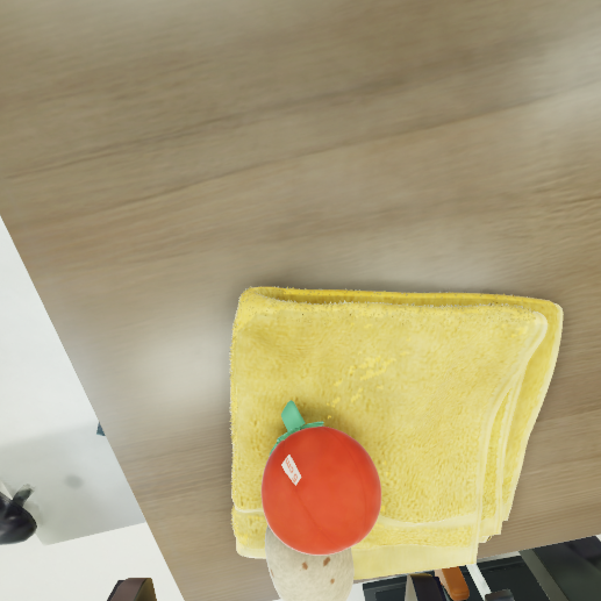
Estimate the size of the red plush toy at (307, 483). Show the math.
Physical span: about 5.1 cm
Opposite edges: (267, 459), (374, 524)
Span in the image = sqrt((374 - 267)^2 + (524 - 459)^2) = 125 px
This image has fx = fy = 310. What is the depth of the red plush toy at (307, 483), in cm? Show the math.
Depth = focal length * physical span / span in the image = 310 * 5.1 / 125 = 12.6 cm
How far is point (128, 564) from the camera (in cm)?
111.9
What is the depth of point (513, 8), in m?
0.135
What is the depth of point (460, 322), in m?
0.145
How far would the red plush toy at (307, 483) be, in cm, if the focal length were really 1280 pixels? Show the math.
Depth = focal length * physical span / span in the image = 1280 * 5.1 / 125 = 52.2 cm
